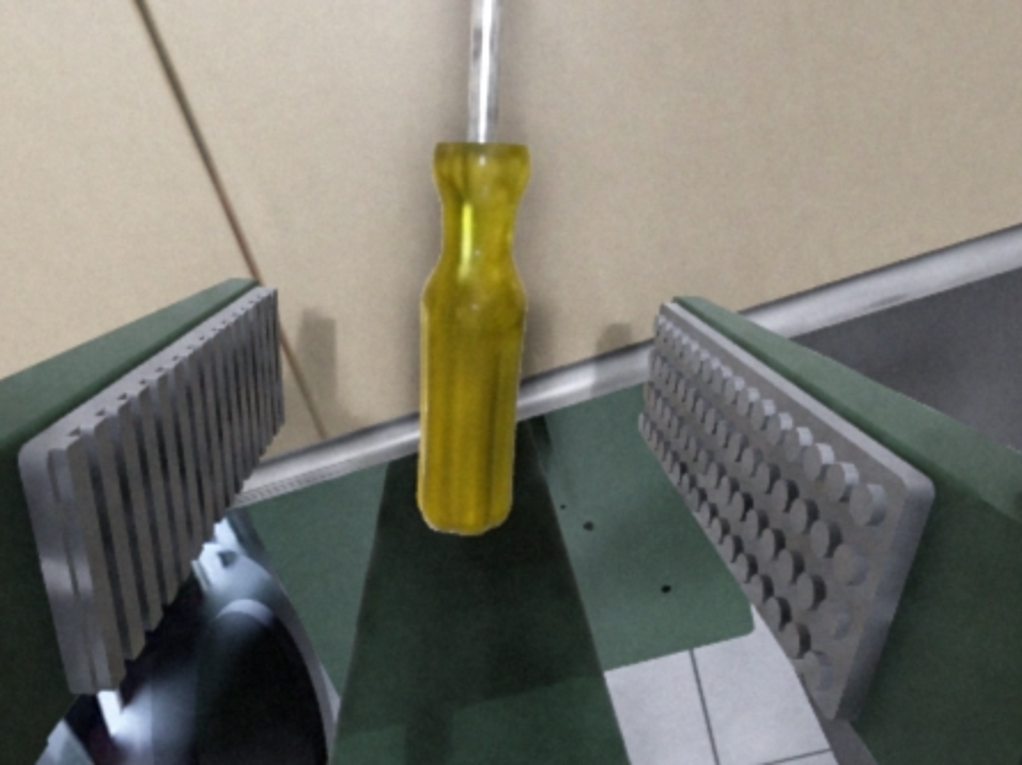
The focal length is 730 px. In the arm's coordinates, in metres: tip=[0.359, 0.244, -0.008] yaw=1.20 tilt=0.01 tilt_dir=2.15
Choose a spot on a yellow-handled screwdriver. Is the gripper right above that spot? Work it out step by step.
Yellow-handled screwdriver: at (458, 382)
Going straight down, the gripper lands at: (461, 320)
Error right in the image ≈ 0.000 m
Error up in the image ≈ -0.013 m
Image right, in the arm's axes = (cos(yaw), sin(yaw)) = (cos(1.20), sin(1.20)) = (0.362, 0.932)
Image up, in the arm's axes = (-sin(yaw), cos(yaw)) = (-0.932, 0.362)
Move = error right × image right + error up × image up = 0.000 × (0.362, 0.932) + (-0.013) × (-0.932, 0.362) = (0.012, -0.005) m
Goal = tip + move = (0.359, 0.244) + (0.012, -0.005) = (0.371, 0.239) m
Length of the move = √(0.012² + (-0.005)²) = 0.013 m
Lined up (within 0.02 m)? 0.013 < 0.02, so yes
